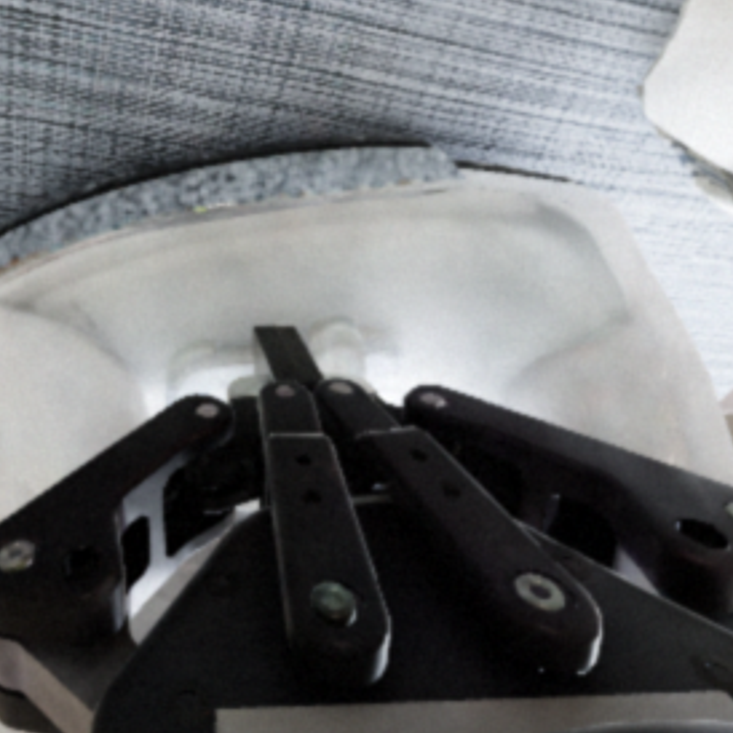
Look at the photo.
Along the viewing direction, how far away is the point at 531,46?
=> about 18.7 cm
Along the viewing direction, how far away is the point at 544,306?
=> about 17.5 cm
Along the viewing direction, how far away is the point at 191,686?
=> about 7.0 cm
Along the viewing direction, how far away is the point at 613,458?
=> about 12.3 cm
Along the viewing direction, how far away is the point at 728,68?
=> about 16.1 cm
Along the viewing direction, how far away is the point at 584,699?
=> about 8.2 cm
